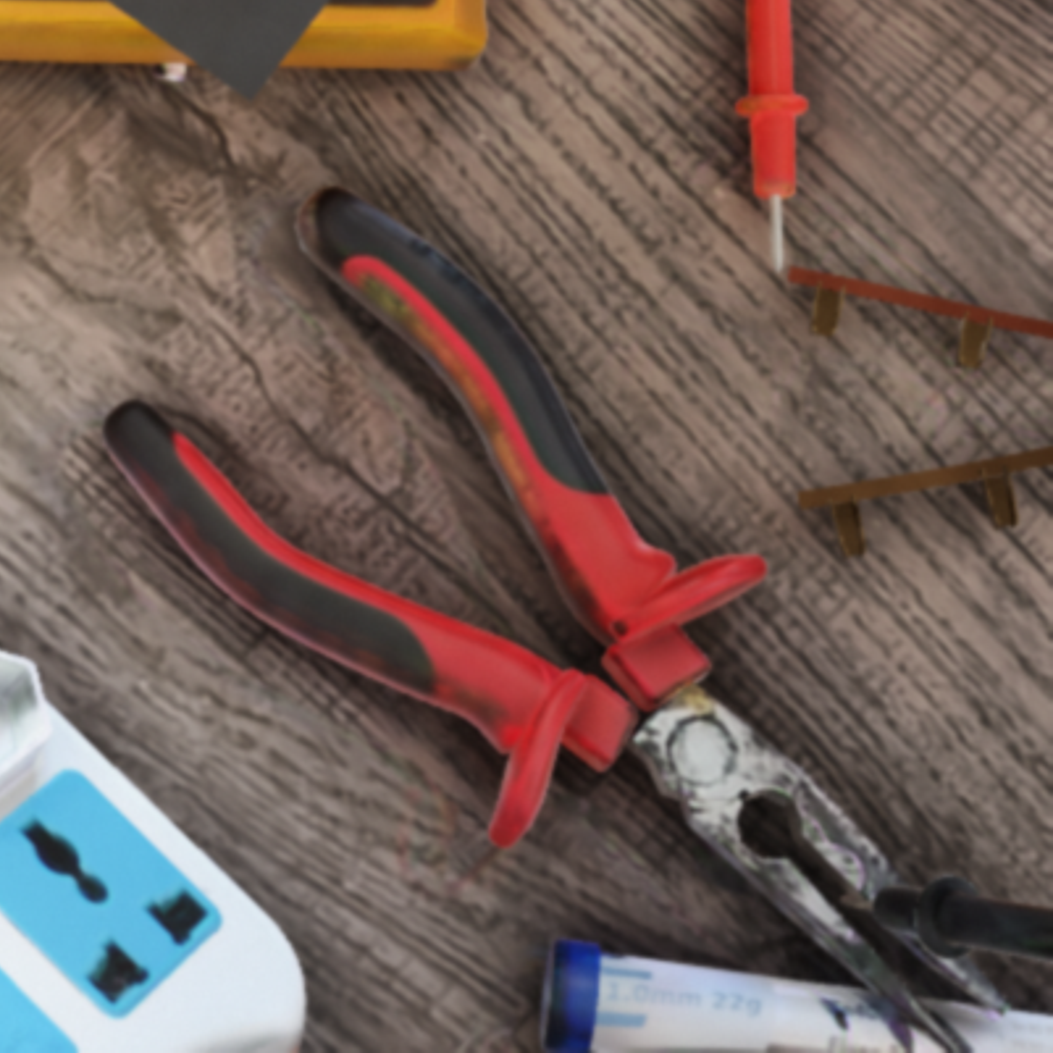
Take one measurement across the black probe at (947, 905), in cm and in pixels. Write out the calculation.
Physical size ≈ 1.2 cm
Edges: (945, 958), (949, 877)
Size in pixels = √((949 − 945)² + (958 − 877)²) = 81 px
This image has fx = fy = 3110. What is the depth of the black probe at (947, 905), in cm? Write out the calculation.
Distance from the camera = focal length × physical size ÷ size in pixels = 3110 × 1.2 ÷ 81 = 46.1 cm
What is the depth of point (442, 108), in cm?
53.2
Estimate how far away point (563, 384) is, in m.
0.519
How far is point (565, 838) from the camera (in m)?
0.499
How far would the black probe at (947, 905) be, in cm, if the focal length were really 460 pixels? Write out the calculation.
Distance from the camera = focal length × physical size ÷ size in pixels = 460 × 1.2 ÷ 81 = 6.8 cm
